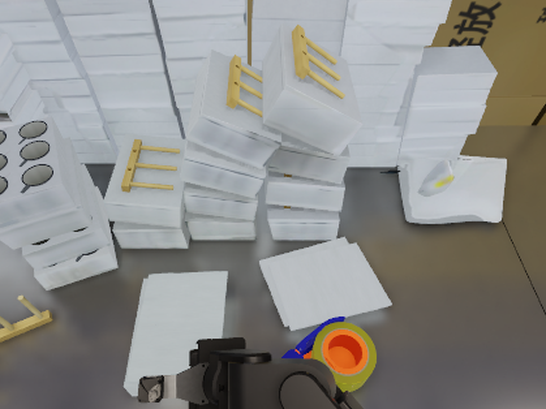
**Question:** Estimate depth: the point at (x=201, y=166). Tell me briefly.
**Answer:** Relative to the camera, the point at (x=201, y=166) sits at a depth of 27.6in.

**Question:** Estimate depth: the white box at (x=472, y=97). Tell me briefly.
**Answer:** Relative to the camera, the white box at (x=472, y=97) sits at a depth of 34.9in.

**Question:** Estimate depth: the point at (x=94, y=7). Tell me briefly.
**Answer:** Relative to the camera, the point at (x=94, y=7) sits at a depth of 29.4in.

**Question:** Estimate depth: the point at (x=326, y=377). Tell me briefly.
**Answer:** Relative to the camera, the point at (x=326, y=377) sits at a depth of 15.1in.

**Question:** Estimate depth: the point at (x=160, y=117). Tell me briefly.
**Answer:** Relative to the camera, the point at (x=160, y=117) sits at a depth of 37.3in.

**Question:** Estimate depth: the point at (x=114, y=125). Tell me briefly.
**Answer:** Relative to the camera, the point at (x=114, y=125) sits at a depth of 37.8in.

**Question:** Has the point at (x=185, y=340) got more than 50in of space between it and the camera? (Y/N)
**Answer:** N.

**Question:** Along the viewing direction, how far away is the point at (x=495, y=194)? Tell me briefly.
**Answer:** Relative to the camera, the point at (x=495, y=194) sits at a depth of 37.7in.

